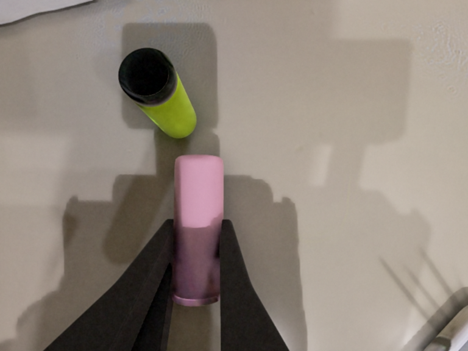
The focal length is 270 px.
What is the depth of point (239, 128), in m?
0.130
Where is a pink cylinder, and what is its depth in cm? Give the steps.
Position in the image: (195, 197)
Edges: (196, 306), (199, 154)
Span in the image = sqrt((199 - 196)^2 + (306 - 154)^2) = 152 px
Actual span ≈ 5.0 cm
Depth = focal length * actual span / span in the image = 270 * 5.0 / 152 = 8.9 cm
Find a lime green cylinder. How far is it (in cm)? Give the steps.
Position in the image: (167, 95)
Edges: (142, 110), (178, 75)
Span in the image = sqrt((178 - 142)^2 + (110 - 75)^2) = 50 px
Actual span ≈ 1.7 cm
Depth = focal length * actual span / span in the image = 270 * 1.7 / 50 = 9.2 cm
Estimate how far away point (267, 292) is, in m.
0.122
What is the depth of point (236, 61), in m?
0.134
